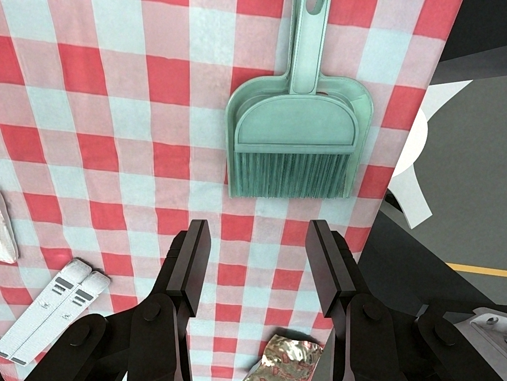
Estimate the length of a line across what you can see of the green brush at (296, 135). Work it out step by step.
Physical size ≈ 15.5 cm
Edges: (296, 28), (296, 198)
Size in the image = 198 − 28 = 170 px
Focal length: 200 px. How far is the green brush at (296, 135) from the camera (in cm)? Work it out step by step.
Depth = focal length × physical size ÷ size in the image = 200 × 15.5 ÷ 170 = 18.2 cm
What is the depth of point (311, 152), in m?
0.20
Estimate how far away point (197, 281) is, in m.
0.09
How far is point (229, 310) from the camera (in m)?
0.32
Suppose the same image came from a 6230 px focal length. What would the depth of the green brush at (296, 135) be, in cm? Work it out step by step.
Depth = focal length × physical size ÷ size in the image = 6230 × 15.5 ÷ 170 = 568.0 cm
